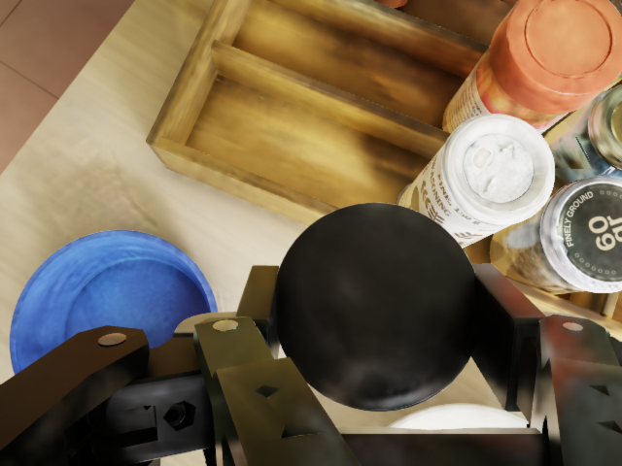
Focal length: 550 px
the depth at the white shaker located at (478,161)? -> 23.8 centimetres
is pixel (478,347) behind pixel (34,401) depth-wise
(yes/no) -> yes
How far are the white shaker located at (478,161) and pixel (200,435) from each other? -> 18.0 centimetres
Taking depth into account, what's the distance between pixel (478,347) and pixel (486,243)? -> 22.0 centimetres
